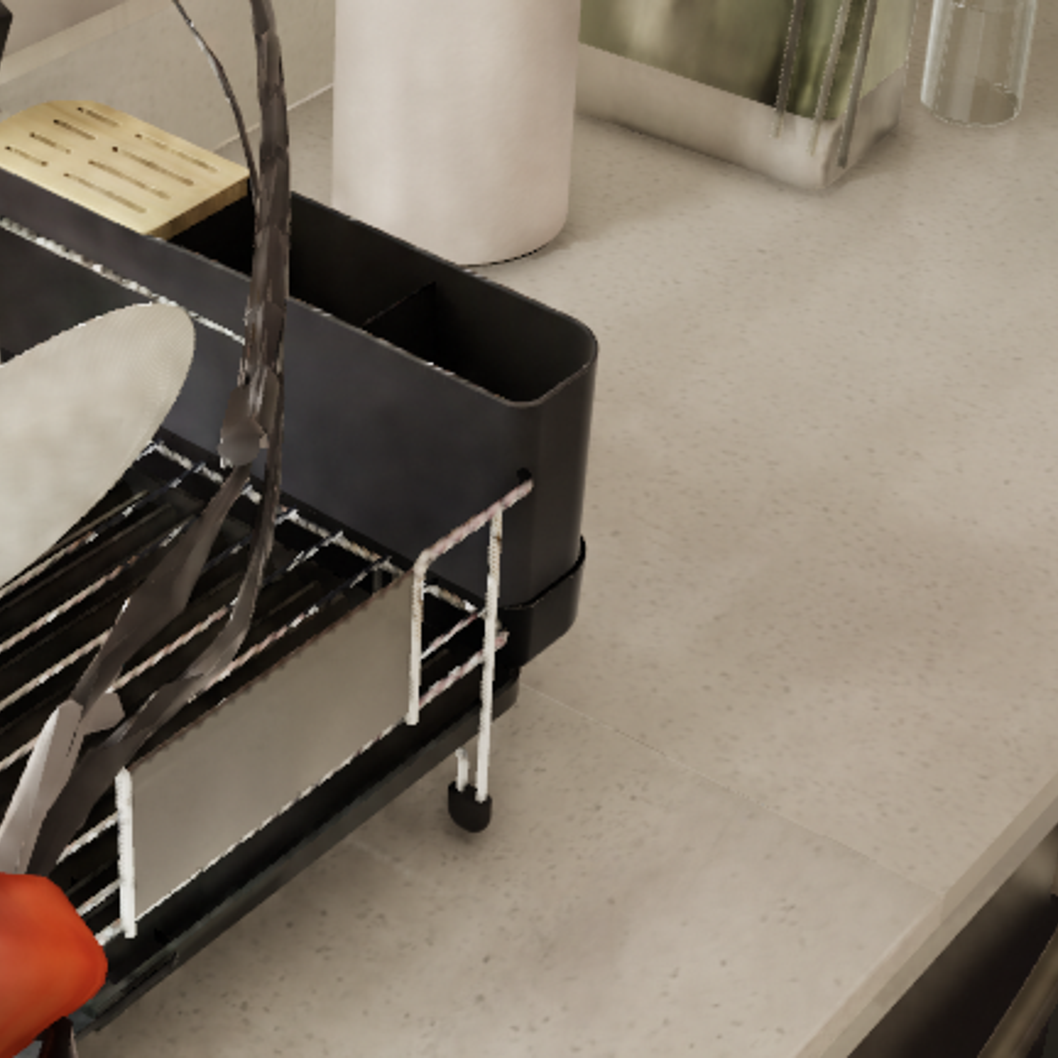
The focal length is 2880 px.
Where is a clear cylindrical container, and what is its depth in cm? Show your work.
Location: (961, 45)
Opposite edges: (925, 52), (1028, 67)
Size in pixels = sqrt((1028 - 925)^2 + (67 - 52)^2) = 104 px
Real size ≈ 6.0 cm
Depth = focal length * real size / size in pixels = 2880 * 6.0 / 104 = 166.2 cm
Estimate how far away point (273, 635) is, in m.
1.112
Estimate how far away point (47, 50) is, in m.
1.487
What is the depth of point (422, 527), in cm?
113.6
